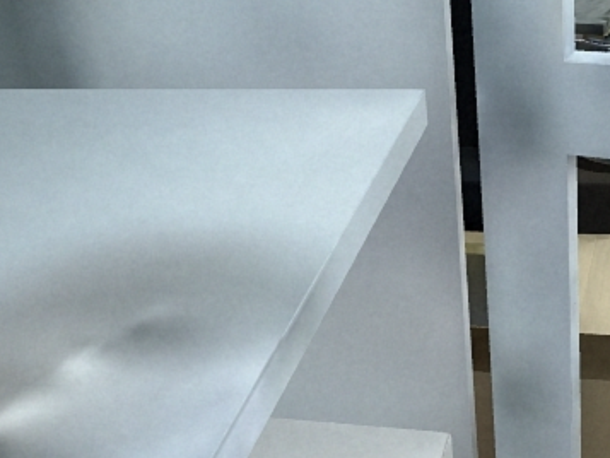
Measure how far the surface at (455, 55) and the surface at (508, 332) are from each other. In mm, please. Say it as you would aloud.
Two hundred seventy-four millimetres.
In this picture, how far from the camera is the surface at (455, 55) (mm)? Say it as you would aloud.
One thousand forty-nine millimetres.
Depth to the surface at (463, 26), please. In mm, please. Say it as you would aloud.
One thousand thirty-six millimetres.
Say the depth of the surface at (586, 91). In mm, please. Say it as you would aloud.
Seven hundred sixty-nine millimetres.
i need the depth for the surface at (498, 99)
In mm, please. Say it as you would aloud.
Eight hundred millimetres.
